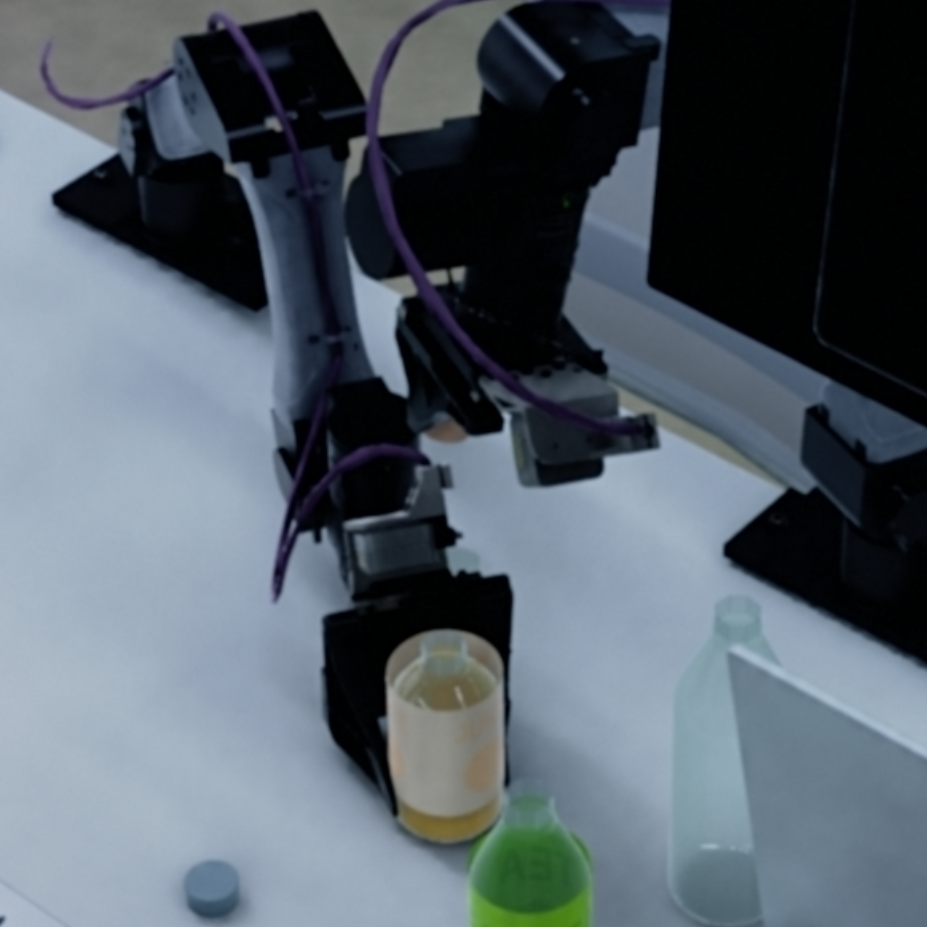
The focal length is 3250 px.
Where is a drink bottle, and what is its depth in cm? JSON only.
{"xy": [444, 755], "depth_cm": 186.1}
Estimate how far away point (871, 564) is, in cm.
201.4
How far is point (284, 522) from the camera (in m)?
2.025
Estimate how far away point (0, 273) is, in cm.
235.6
